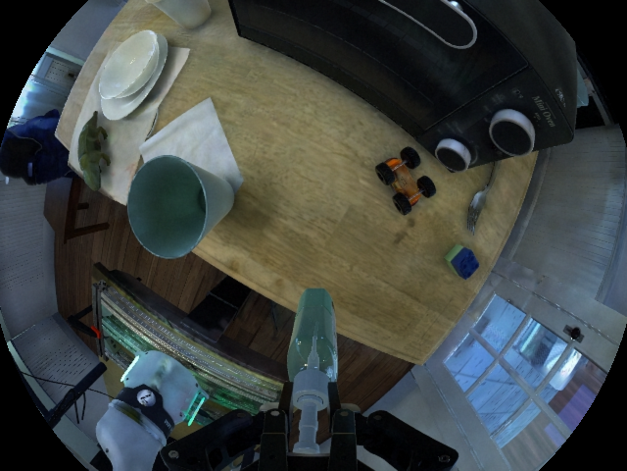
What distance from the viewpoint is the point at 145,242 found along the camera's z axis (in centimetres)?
16.6

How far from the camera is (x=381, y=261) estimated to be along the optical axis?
11.78 inches

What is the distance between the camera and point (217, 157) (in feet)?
0.89

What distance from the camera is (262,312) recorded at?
130.0cm

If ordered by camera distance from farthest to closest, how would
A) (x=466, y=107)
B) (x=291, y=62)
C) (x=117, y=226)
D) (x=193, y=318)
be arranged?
(x=117, y=226), (x=193, y=318), (x=291, y=62), (x=466, y=107)

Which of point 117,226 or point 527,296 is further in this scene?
point 117,226

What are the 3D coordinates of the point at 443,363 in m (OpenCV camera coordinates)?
(0.895, 0.881, 1.191)

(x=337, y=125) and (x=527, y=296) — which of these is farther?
(x=527, y=296)

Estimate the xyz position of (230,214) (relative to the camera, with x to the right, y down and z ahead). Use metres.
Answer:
(-0.112, -0.028, 0.288)

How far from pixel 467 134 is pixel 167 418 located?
1.903 feet

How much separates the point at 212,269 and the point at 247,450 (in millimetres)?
1305

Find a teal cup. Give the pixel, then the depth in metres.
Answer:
(167, 228), 0.203 metres

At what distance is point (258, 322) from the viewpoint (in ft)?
4.31

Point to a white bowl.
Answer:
(126, 67)

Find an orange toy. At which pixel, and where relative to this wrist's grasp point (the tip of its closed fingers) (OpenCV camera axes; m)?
[405,191], offset (0.111, -0.171, 0.108)

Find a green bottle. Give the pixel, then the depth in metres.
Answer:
(312, 305), 0.206 metres

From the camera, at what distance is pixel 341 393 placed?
4.733 ft

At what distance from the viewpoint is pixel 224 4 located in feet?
0.72

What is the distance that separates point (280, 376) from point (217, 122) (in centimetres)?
48.3

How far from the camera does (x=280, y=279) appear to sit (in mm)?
304

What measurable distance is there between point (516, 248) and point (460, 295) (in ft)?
4.37
